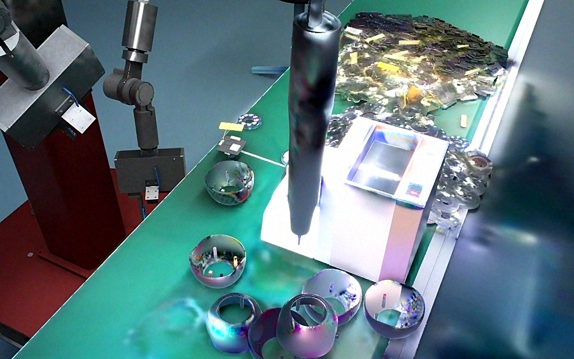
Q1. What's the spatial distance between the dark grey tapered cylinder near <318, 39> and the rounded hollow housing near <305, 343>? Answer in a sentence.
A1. The distance separating the dark grey tapered cylinder near <318, 39> and the rounded hollow housing near <305, 343> is roughly 0.315m.

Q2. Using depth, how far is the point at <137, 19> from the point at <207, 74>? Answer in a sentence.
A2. distance from the point at <137, 19> to the point at <207, 74> is roughly 1.454m

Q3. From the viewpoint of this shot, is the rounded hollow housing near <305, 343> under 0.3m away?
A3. No

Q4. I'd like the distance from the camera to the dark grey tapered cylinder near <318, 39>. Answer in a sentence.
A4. The camera sees the dark grey tapered cylinder near <318, 39> at a depth of 0.504m.

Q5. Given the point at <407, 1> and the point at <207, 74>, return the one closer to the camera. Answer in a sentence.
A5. Of the point at <407, 1> and the point at <207, 74>, the lower depth value goes to the point at <407, 1>.

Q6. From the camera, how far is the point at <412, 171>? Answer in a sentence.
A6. The point at <412, 171> has a depth from the camera of 0.663m.

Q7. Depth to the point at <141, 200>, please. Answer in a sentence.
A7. The scene depth at the point at <141, 200> is 1.252m.

